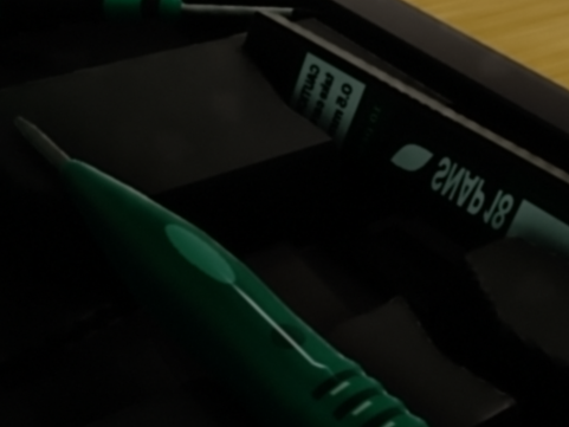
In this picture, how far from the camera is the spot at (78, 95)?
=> 0.183 m
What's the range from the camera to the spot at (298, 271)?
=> 0.160 m
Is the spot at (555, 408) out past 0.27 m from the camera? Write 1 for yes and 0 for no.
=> 0
